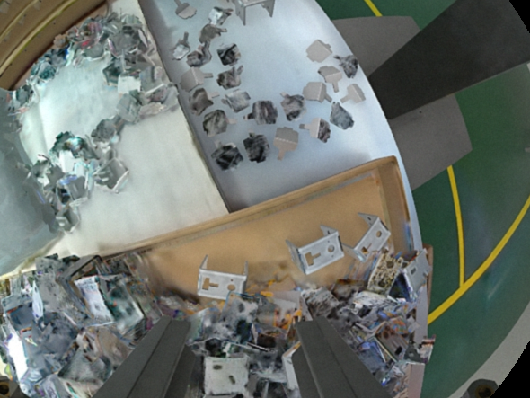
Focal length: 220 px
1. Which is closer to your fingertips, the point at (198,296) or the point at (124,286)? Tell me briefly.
That's the point at (124,286).
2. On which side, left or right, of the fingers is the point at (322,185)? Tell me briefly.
Right, no doubt.
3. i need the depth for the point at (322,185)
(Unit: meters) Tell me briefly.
The camera is 0.148 m from the point at (322,185).
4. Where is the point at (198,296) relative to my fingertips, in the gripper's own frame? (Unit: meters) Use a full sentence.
It's 0.040 m to the left, 0.032 m down and 0.101 m forward in the gripper's frame.
